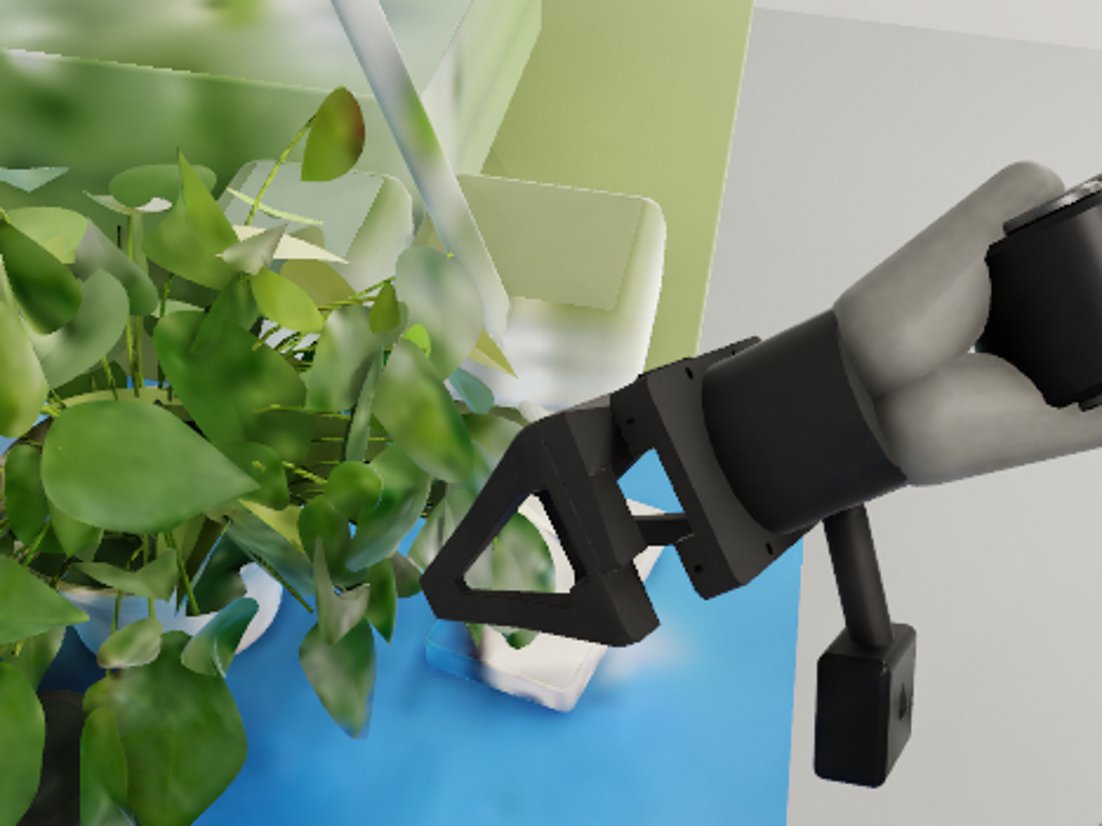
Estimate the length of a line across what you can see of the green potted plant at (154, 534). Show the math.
Actual size: about 30.9 cm
Endpoints: (89, 216), (210, 804)
Apparent size = sqrt((210 - 89)^2 + (804 - 216)^2) = 600 px
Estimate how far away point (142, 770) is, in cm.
67.8
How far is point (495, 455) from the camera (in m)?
0.75
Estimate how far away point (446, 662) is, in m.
0.85
